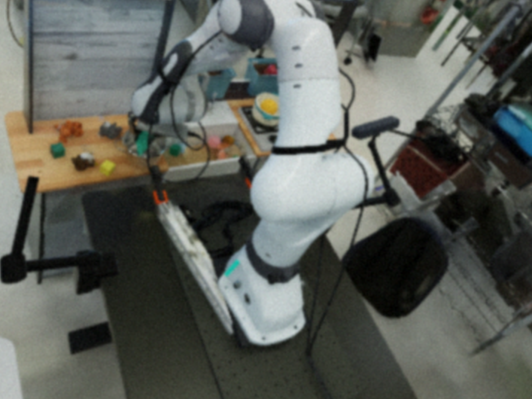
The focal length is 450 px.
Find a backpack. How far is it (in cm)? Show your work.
Location: (403, 285)
Edge pixels: (363, 297), (433, 228)
Span in pixels = √((433 - 363)² + (297 - 228)²) = 98 px
True span ≈ 44.6 cm
Depth = focal length × true span / span in pixels = 450 × 44.6 / 98 = 204.8 cm
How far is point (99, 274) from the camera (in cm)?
93.6
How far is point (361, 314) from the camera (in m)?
1.148
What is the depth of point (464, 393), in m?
1.914
